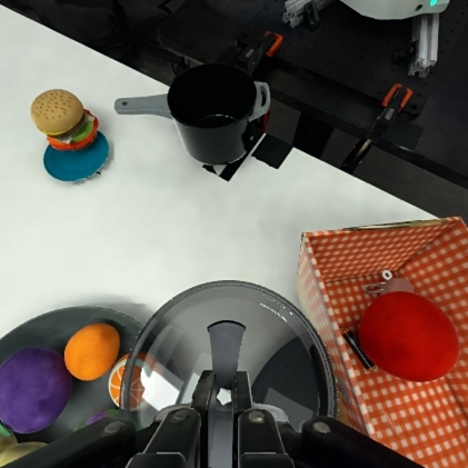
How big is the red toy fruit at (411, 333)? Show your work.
Real size: about 7.3 cm
Opposite edges: (391, 374), (429, 300)
Apparent size = sqrt((429 - 391)^2 + (374 - 300)^2) = 83 px
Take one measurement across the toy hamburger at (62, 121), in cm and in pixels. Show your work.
Real size: about 7.3 cm
Opposite edges: (46, 137), (82, 102)
Apparent size = sqrt((82 - 46)^2 + (137 - 102)^2) = 50 px
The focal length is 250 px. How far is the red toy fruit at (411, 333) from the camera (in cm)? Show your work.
Depth = focal length * real size / apparent size = 250 * 7.3 / 83 = 22.0 cm
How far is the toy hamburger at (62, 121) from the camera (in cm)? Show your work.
Depth = focal length * real size / apparent size = 250 * 7.3 / 50 = 36.5 cm
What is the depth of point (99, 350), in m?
0.26
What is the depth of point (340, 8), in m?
0.42
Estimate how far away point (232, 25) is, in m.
0.43
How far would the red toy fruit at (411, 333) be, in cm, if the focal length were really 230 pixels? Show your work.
Depth = focal length * real size / apparent size = 230 * 7.3 / 83 = 20.2 cm
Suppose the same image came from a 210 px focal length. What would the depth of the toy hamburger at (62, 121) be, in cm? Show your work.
Depth = focal length * real size / apparent size = 210 * 7.3 / 50 = 30.7 cm
